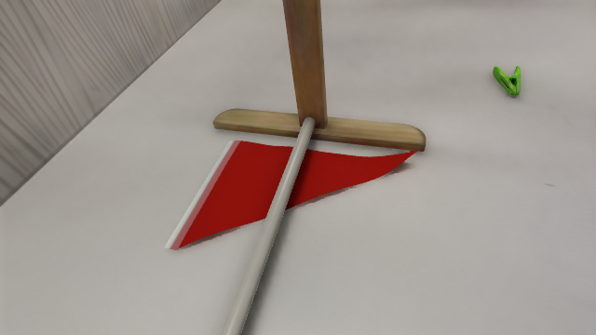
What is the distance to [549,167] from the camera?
0.988 feet

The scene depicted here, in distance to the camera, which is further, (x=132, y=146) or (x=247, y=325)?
(x=132, y=146)

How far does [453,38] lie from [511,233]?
316mm

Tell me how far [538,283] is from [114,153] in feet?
1.334

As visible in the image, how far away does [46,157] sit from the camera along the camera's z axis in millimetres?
386

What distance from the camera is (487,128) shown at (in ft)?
1.127

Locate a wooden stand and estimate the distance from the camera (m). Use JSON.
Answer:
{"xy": [302, 59], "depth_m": 0.303}

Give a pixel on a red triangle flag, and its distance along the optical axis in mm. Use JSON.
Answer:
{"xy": [246, 168], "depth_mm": 339}

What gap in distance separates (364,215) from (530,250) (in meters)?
0.120

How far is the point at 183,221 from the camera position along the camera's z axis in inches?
11.94

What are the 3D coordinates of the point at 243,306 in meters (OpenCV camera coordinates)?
(-0.035, 0.089, 0.222)

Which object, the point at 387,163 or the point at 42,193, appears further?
the point at 42,193

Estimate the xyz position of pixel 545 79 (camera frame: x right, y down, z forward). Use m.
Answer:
(0.277, -0.099, 0.389)

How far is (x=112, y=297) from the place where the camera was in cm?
26.2

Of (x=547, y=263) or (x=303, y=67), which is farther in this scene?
(x=303, y=67)

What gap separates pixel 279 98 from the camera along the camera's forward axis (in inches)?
16.64

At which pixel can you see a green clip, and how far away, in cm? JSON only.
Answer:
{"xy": [505, 79], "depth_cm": 37.9}

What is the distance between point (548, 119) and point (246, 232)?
312mm

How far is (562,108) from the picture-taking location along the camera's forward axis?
35.2cm

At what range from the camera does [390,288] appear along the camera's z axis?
0.796 feet
